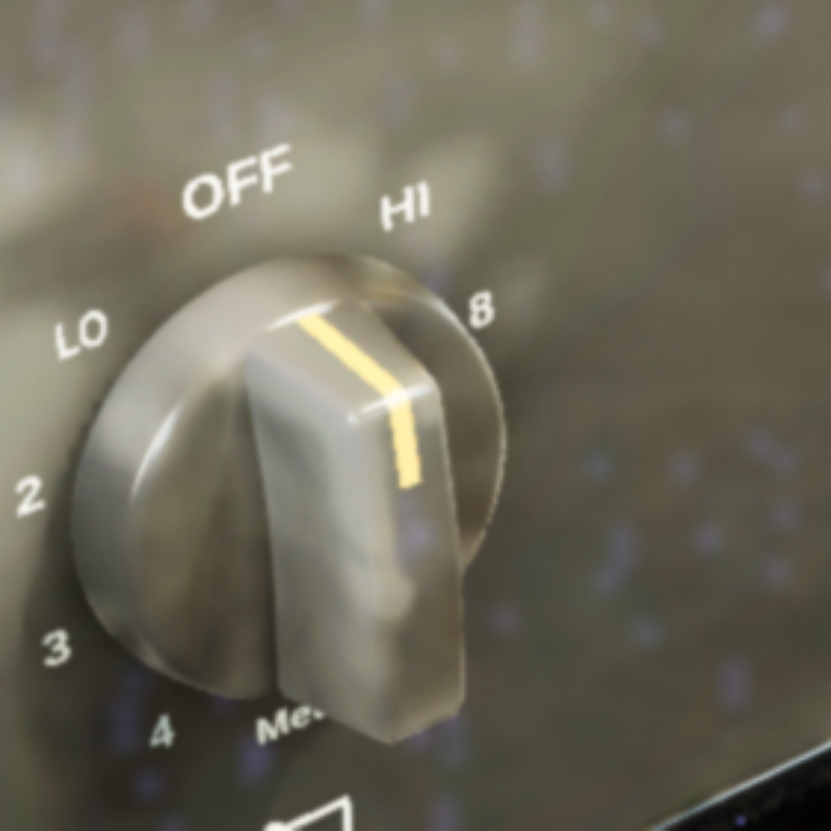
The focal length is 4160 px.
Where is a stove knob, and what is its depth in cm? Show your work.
Pixel: (368, 462)
Edges: (251, 697), (326, 251)
Span in the image = sqrt((326 - 251)^2 + (697 - 251)^2) = 452 px
Real span ≈ 4.7 cm
Depth = focal length * real span / span in the image = 4160 * 4.7 / 452 = 43.3 cm
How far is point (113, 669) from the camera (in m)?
0.428
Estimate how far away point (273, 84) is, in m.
0.411
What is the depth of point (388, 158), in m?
0.423
